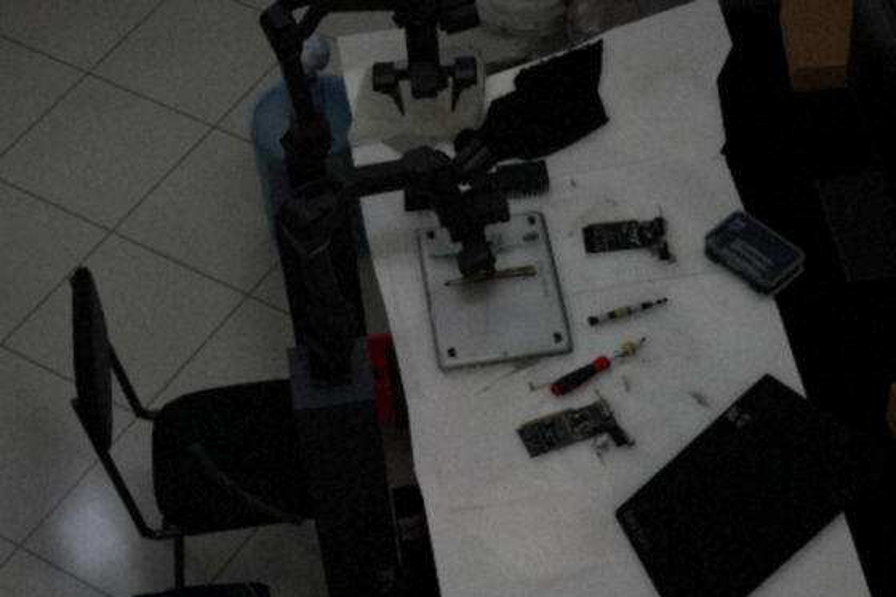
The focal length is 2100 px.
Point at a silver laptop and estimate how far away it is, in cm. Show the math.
Location: (517, 304)
Edge pixels: (427, 302), (558, 280)
Size in pixels = √((558 - 427)² + (302 - 280)²) = 133 px
Actual size ≈ 22.9 cm
Depth = focal length · actual size / size in pixels = 2100 · 22.9 / 133 = 361.6 cm
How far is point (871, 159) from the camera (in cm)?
377.2
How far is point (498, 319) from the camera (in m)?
3.583
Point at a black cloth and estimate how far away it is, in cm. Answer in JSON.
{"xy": [560, 104], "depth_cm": 391.8}
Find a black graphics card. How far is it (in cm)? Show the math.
Location: (556, 432)
Edge pixels: (531, 456), (614, 417)
Size in pixels = √((614 - 531)² + (456 - 417)²) = 92 px
Actual size ≈ 15.4 cm
Depth = focal length · actual size / size in pixels = 2100 · 15.4 / 92 = 351.5 cm
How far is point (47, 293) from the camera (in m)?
4.839
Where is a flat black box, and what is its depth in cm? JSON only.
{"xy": [700, 567], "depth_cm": 323.5}
